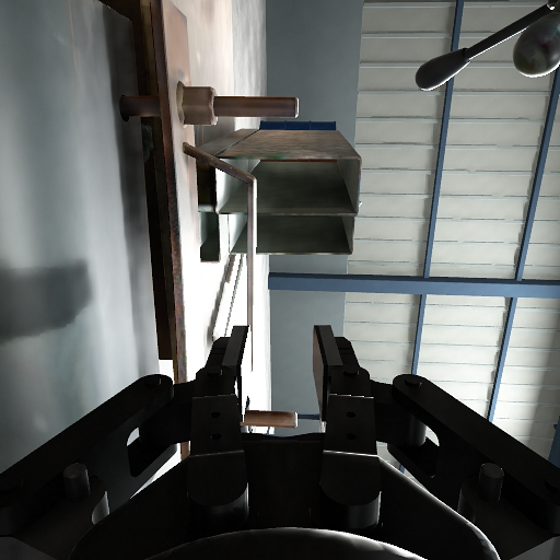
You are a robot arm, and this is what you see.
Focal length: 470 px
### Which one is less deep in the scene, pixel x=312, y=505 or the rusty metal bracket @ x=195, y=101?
pixel x=312, y=505

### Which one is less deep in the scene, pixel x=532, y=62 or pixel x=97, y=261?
pixel x=97, y=261

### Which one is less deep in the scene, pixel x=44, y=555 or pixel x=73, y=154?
pixel x=44, y=555

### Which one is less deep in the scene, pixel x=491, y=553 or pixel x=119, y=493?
pixel x=491, y=553

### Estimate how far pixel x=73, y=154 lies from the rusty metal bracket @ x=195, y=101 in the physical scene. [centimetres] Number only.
7.1

